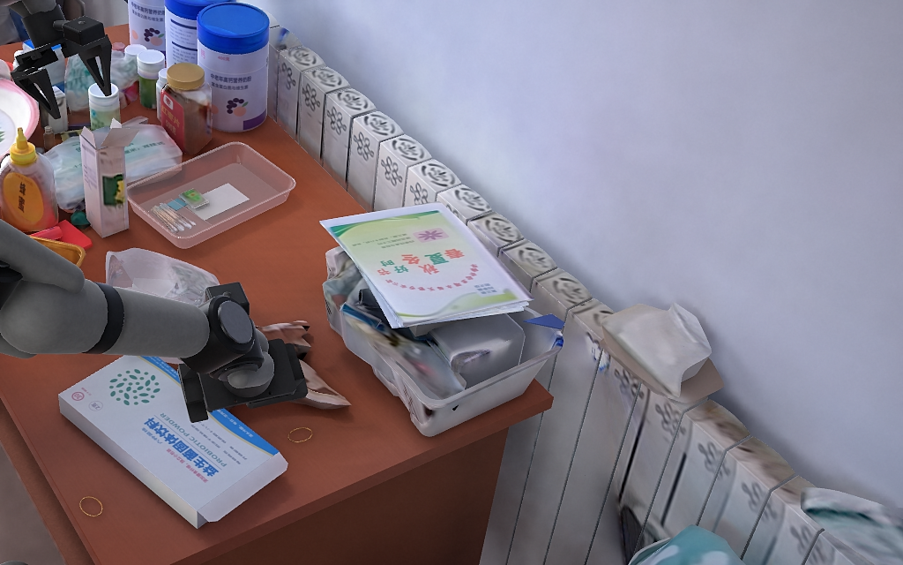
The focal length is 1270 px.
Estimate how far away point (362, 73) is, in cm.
232.2
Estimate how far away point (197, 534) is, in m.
1.62
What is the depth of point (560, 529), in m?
2.11
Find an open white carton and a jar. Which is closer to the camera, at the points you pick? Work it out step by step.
Open white carton: at (106, 141), depth ≈ 193.0 cm
Jar: at (179, 111), depth ≈ 217.7 cm
Compare the depths: 193.0 < 217.7
Answer: open white carton
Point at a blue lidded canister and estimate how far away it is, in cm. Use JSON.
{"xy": [234, 75], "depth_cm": 221.9}
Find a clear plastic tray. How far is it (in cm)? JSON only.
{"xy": [261, 177], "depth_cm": 220.1}
